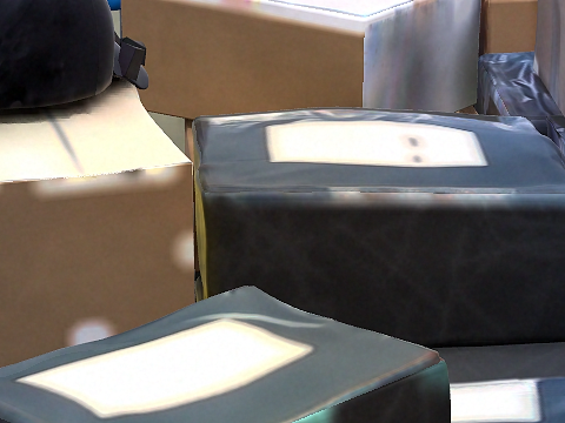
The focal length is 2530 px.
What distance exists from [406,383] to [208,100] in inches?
33.61

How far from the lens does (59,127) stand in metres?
2.33

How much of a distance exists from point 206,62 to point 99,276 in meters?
0.47

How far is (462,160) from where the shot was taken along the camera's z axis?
93.79 inches

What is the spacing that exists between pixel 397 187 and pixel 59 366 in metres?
0.53

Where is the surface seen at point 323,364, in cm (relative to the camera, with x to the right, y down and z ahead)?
(3.0, 11.3, 186.3)

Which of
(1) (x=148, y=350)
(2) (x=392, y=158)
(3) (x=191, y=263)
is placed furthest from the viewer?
(2) (x=392, y=158)

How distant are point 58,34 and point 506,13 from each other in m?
1.93

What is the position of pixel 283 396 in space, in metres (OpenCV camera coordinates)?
(0.000, 0.133, 1.817)

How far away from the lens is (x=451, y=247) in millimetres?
2315

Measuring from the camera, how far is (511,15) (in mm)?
4163

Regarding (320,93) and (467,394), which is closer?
(467,394)

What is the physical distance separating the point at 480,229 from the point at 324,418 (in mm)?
556

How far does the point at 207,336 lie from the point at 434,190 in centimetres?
44.7

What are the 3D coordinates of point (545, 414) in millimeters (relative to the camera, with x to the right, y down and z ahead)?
(229, 177, 2198)

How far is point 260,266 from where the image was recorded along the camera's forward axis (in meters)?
2.31

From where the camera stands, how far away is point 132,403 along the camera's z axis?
70.91 inches

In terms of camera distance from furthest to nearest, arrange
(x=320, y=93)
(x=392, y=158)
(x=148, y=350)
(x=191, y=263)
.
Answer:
(x=320, y=93) → (x=392, y=158) → (x=191, y=263) → (x=148, y=350)

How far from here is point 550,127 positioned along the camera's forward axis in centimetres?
253.3

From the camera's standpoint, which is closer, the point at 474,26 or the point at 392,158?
the point at 392,158

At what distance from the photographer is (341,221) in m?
2.30

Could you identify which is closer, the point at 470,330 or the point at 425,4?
the point at 470,330

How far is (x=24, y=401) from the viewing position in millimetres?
1788
